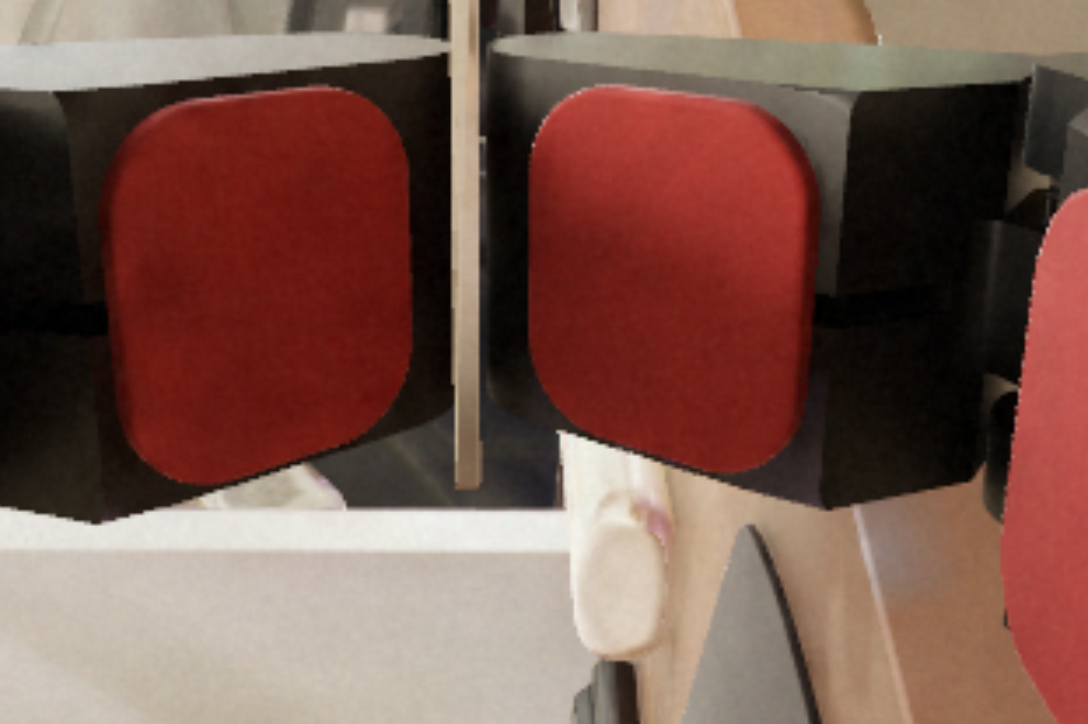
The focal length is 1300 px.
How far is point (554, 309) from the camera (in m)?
0.127
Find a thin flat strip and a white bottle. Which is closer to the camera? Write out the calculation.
Thin flat strip: pixel (470, 334), depth: about 12.4 cm
White bottle: pixel (627, 624), depth: about 34.3 cm
Compare the depths: 12.4 < 34.3
Answer: thin flat strip
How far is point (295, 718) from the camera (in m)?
0.503
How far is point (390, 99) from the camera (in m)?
0.122
